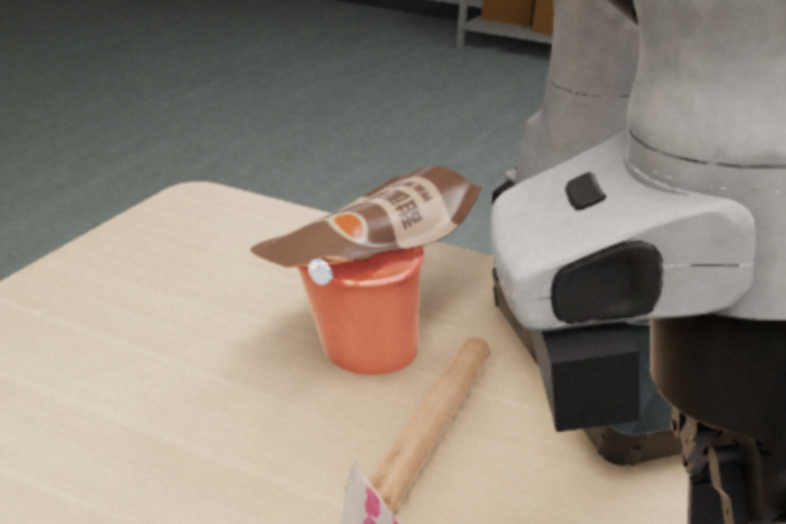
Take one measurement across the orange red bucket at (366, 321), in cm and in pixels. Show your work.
Physical size ≈ 9.0 cm
Edges: (315, 322), (418, 321)
Size in pixels = √((418 - 315)² + (322 - 321)²) = 103 px
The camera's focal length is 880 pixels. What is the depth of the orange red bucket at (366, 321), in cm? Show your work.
Depth = focal length · physical size / size in pixels = 880 · 9.0 / 103 = 76.9 cm
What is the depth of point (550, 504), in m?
0.657
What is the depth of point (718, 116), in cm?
22.6
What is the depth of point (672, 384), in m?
0.292
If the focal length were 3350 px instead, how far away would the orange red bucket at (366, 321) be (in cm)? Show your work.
Depth = focal length · physical size / size in pixels = 3350 · 9.0 / 103 = 292.7 cm
